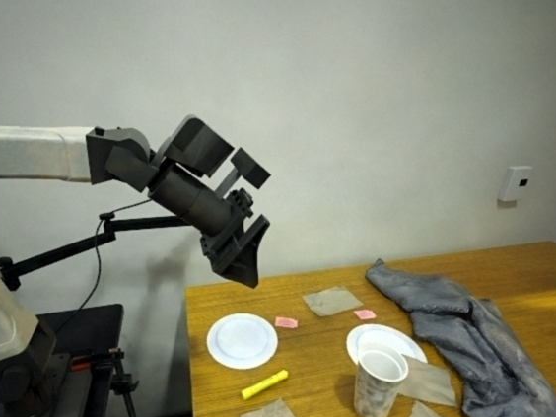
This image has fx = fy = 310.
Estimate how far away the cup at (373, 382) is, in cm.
55.9
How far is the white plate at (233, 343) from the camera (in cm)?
82.8
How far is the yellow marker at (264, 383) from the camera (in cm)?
69.4
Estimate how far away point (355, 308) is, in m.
0.938
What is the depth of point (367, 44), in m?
0.864
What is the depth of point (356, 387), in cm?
63.2
